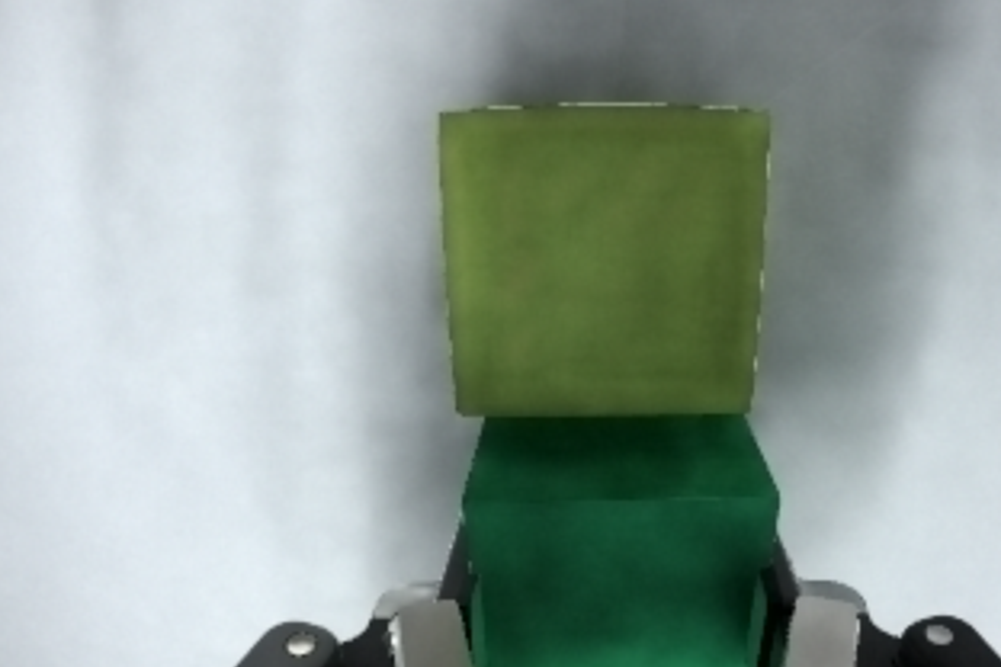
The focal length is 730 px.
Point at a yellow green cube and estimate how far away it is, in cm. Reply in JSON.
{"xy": [665, 264], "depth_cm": 11.9}
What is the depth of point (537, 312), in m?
0.122
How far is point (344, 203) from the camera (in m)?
0.166
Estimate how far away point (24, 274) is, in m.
0.170
